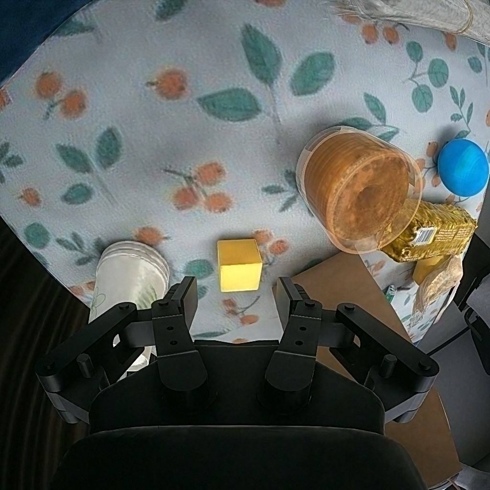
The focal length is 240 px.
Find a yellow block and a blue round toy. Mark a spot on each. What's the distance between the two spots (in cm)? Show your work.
Yellow block: pixel (238, 266), depth ≈ 20.0 cm
Blue round toy: pixel (466, 163), depth ≈ 15.3 cm
Difference across the image ≈ 23.6 cm
Depth difference = 20.0 − 15.3 = 4.7 cm
Total distance = √(difference across the image² + depth difference²) = √(23.6² + 4.7²) = 24.1 cm
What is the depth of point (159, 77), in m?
0.130
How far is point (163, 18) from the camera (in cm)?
10.3
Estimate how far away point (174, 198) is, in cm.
19.2
